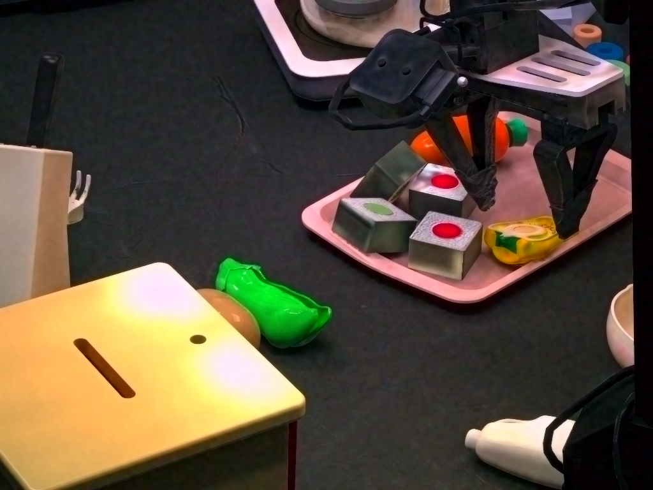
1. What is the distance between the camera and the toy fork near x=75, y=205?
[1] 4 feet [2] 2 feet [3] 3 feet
[1] 4 feet
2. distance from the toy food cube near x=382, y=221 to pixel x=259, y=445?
1 foot
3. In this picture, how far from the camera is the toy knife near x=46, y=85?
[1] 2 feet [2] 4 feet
[2] 4 feet
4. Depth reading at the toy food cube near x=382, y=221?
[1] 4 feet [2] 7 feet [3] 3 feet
[1] 4 feet
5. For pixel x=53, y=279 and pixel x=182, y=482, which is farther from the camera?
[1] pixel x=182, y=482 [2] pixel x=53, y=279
[2] pixel x=53, y=279
